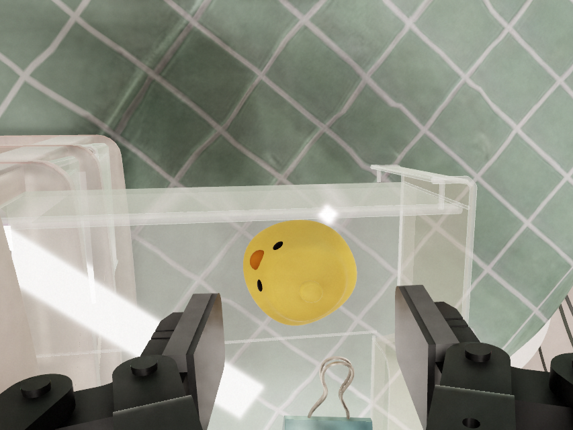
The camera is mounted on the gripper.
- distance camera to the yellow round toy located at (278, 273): 18.1 cm
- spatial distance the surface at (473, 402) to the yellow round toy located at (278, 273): 10.1 cm
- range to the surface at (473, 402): 8.5 cm
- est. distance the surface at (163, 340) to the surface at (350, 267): 7.8 cm
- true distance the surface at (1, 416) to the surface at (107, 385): 2.1 cm
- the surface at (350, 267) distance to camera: 19.2 cm
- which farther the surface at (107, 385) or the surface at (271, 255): The surface at (271, 255)
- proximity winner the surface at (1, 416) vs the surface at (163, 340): The surface at (1, 416)
